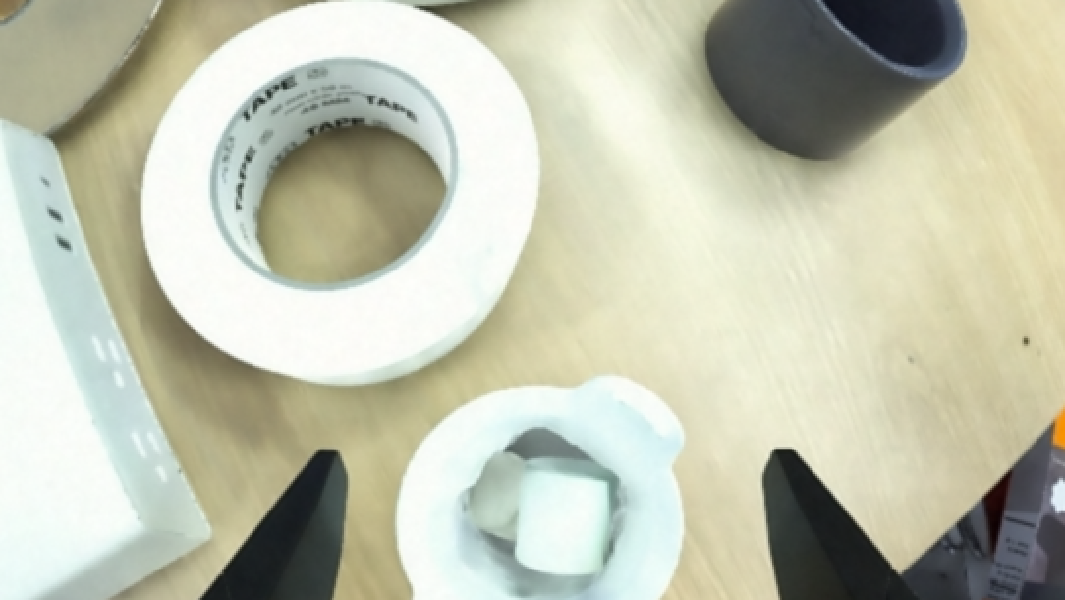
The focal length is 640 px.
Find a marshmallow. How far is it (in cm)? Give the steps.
Pixel: (586, 490)
Opposite edges: (518, 511), (612, 522)
Apparent span = √((612 - 518)² + (522 - 511)²) = 95 px
True span ≈ 2.8 cm
Depth = focal length · true span / apparent span = 640 · 2.8 / 95 = 18.9 cm
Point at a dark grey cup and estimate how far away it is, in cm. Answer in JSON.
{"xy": [838, 40], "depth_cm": 18.9}
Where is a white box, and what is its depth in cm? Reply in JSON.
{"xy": [40, 317], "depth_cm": 16.5}
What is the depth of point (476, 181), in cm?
19.5
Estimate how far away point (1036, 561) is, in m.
0.434
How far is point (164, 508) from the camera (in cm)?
18.8
